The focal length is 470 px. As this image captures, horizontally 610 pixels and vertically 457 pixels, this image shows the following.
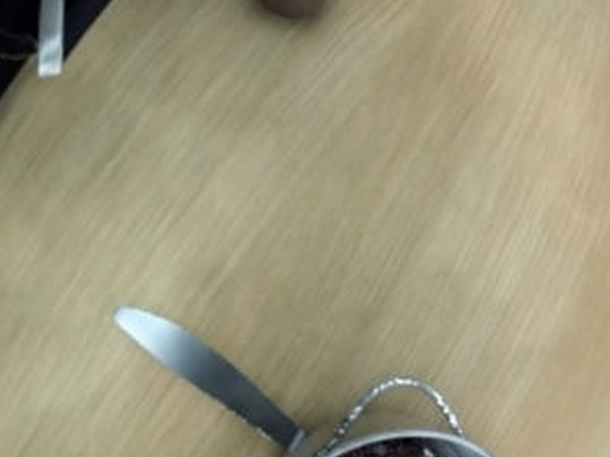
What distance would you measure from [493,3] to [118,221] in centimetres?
29.0

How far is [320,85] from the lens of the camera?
261 millimetres

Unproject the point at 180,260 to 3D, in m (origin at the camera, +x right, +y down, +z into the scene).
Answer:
(-0.062, 0.015, 0.229)

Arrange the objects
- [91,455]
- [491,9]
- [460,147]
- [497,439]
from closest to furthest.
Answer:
1. [91,455]
2. [497,439]
3. [460,147]
4. [491,9]

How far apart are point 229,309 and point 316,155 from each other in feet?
0.305

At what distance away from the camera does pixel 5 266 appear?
8.39 inches

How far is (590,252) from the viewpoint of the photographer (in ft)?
0.886

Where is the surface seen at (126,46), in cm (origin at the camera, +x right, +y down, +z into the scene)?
(-10.0, -10.9, 24.9)

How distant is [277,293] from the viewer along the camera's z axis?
0.764 feet

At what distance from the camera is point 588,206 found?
277 mm

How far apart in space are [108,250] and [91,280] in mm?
18

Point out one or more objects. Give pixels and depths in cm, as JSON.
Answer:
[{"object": "silver knife", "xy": [205, 367], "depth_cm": 21.8}]

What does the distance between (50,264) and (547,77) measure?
333mm

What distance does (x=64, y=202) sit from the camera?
0.739ft

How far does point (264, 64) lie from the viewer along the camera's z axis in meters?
0.259

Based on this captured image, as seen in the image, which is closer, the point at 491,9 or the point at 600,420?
the point at 600,420

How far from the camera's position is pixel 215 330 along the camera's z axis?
0.224m

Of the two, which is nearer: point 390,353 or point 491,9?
point 390,353
